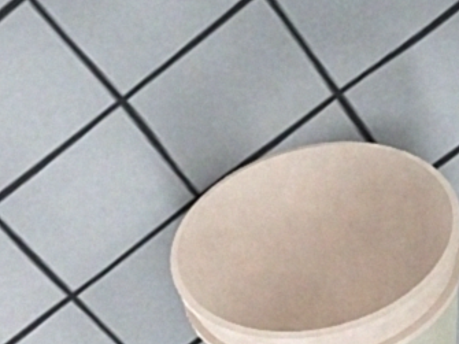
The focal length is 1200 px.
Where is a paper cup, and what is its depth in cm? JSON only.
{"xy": [350, 298], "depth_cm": 35.5}
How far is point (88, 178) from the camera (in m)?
0.32
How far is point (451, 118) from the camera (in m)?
0.34
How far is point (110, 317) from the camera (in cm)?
34.9
